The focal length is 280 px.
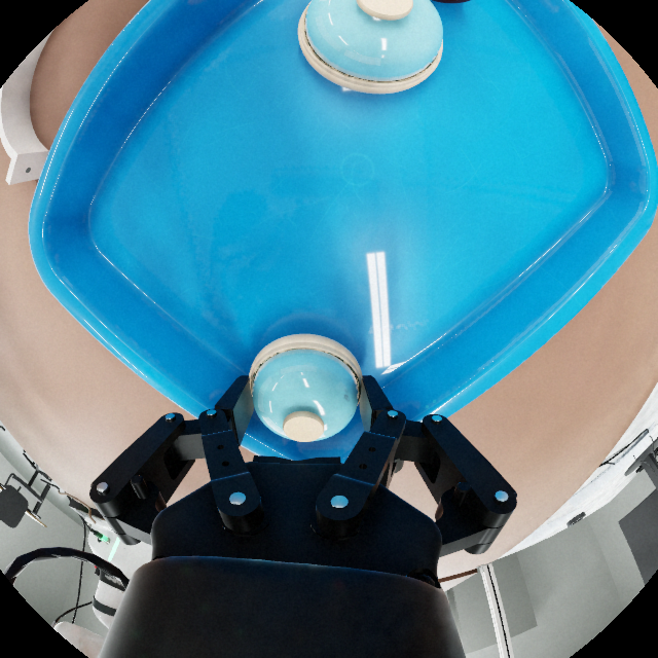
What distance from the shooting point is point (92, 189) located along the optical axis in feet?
0.343

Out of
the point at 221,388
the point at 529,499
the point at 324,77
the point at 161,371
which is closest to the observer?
the point at 324,77

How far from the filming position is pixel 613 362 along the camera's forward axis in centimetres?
18.8

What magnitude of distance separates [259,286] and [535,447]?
0.338 metres

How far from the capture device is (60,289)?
10.4 centimetres

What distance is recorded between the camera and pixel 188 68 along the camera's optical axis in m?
0.083

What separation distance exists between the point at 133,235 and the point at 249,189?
0.244 ft

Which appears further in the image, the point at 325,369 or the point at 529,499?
the point at 529,499

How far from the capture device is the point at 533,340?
124 millimetres

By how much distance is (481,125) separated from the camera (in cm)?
10.1

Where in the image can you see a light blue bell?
[311,387]

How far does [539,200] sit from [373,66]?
0.380 ft

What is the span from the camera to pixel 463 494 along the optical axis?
0.228ft

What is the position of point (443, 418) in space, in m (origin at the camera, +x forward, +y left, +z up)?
(0.110, -0.049, -0.039)

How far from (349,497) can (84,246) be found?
187 mm

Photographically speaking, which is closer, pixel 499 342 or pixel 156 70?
pixel 156 70

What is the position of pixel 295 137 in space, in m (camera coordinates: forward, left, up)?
(0.107, 0.015, 0.088)

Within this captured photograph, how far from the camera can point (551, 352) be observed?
0.176 metres
